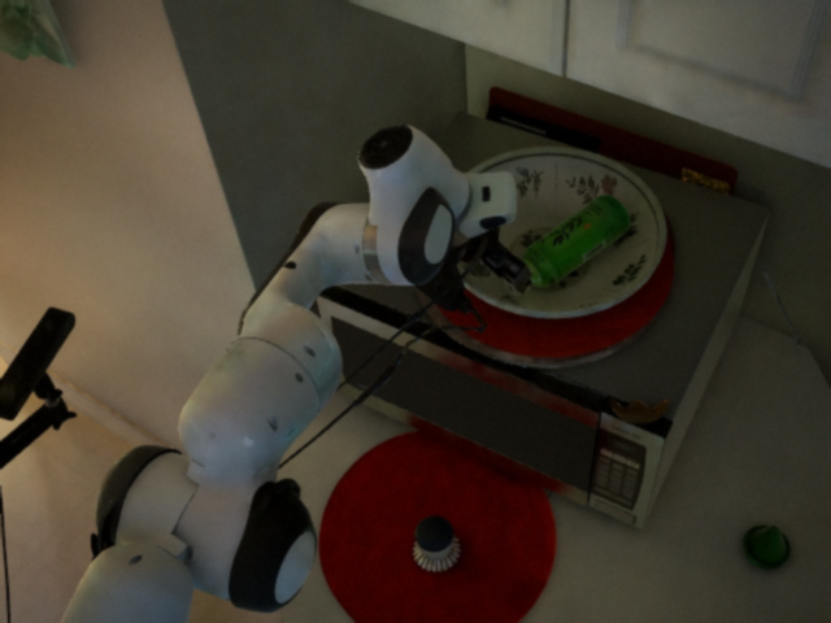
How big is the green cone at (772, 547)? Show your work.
Actual span ≈ 7.3 cm
Edges: (742, 547), (790, 547)
Span in the image = 790 − 742 = 48 px
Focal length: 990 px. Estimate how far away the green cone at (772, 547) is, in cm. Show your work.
Distance from the camera = focal length × actual span ÷ span in the image = 990 × 7.3 ÷ 48 = 150.6 cm
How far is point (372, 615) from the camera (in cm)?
148.1
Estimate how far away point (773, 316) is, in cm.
172.2
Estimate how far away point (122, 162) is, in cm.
140.3
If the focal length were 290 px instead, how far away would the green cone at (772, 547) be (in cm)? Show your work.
Distance from the camera = focal length × actual span ÷ span in the image = 290 × 7.3 ÷ 48 = 44.1 cm
